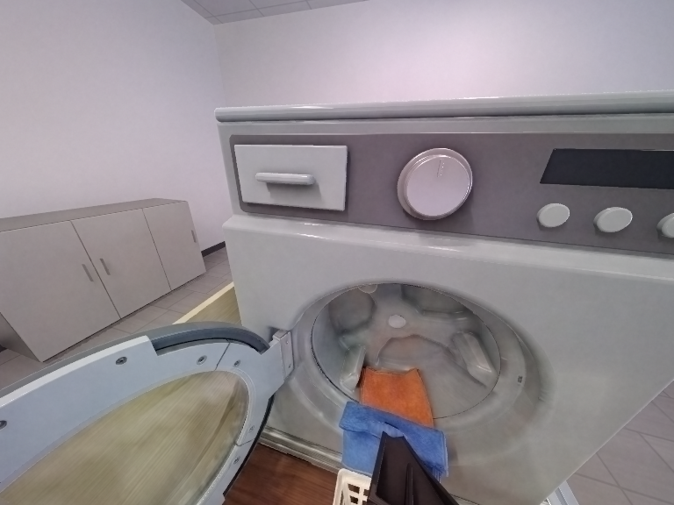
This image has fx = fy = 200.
**What distance is the washing machine dial near (442,180) from the camera at (inches)? Just the number.**
5.2

**The washing machine soap drawer near (266,164) is how far from the camera (inches)? Just the number.**
6.8

**What is the depth value of the point at (224,364) (inches)? Just the number.**
7.0

**depth of the point at (528,482)
Measure in inches. Just the number.**
8.7

**What's the depth to the point at (319,207) (inches)? Just the number.**
6.9

**How far back from the lens is the point at (633,466) (inches)? Just the number.**
38.6

**please estimate depth for the point at (662,353)
Measure in inches. Just the number.**
5.5

